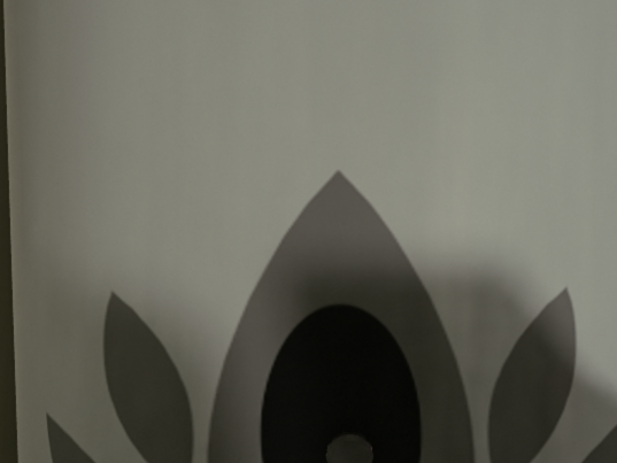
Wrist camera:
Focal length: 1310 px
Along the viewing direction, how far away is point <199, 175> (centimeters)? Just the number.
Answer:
12.2
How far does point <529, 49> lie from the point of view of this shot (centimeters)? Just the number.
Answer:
12.2
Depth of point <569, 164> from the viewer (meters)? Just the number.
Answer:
0.124
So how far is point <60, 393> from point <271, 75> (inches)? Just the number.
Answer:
1.5
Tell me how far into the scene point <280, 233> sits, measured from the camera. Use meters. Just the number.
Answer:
0.121
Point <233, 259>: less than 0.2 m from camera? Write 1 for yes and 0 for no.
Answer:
1
